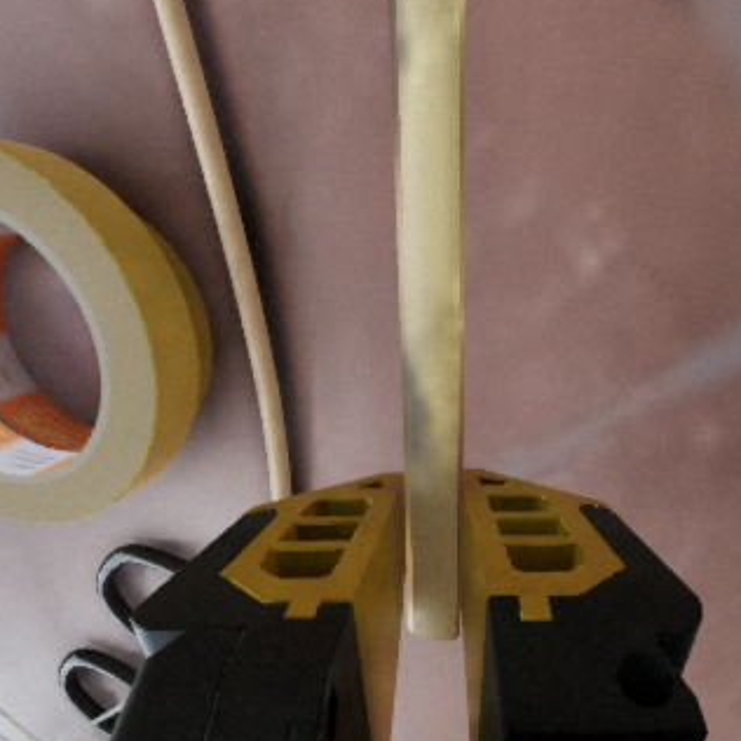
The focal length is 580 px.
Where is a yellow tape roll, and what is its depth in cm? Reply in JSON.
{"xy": [109, 259], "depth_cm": 14.1}
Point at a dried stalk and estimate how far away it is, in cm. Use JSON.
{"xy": [413, 99], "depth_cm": 8.9}
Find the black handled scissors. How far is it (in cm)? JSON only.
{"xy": [120, 615], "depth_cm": 22.6}
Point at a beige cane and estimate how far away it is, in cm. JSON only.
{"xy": [270, 392], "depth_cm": 17.5}
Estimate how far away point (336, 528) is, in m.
0.10
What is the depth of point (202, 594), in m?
0.07
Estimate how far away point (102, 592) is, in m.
0.22
